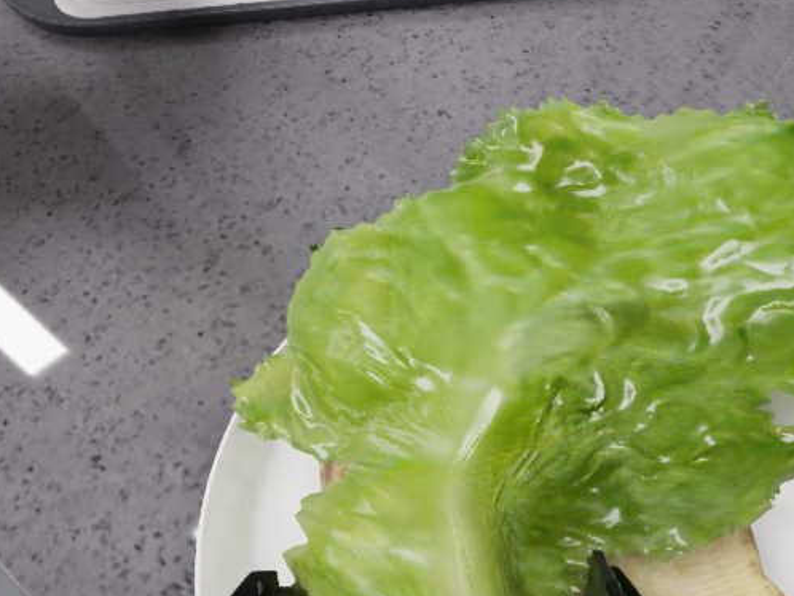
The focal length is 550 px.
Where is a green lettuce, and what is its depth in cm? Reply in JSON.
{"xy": [479, 504], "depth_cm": 10.1}
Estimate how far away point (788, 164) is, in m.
0.108
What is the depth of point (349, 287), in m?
0.122
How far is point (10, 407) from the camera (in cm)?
19.1
